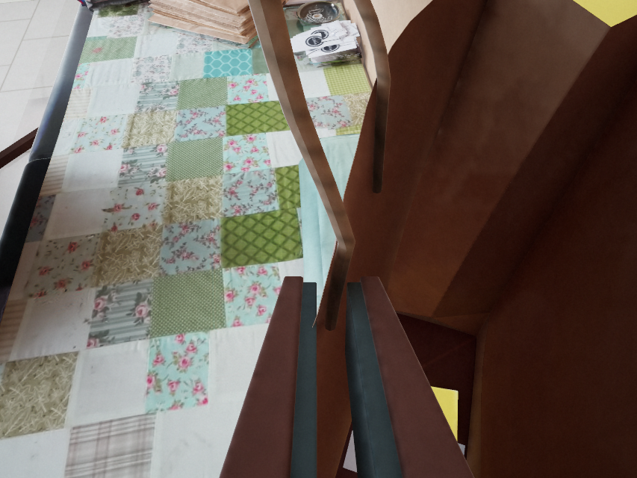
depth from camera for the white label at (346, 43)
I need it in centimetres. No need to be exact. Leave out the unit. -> 79
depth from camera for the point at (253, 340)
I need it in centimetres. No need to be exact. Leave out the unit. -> 49
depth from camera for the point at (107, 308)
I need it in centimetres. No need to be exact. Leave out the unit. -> 52
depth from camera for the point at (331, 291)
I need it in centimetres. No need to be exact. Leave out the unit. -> 10
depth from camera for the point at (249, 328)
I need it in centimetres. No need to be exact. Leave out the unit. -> 50
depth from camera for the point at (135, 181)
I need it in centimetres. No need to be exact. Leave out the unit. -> 64
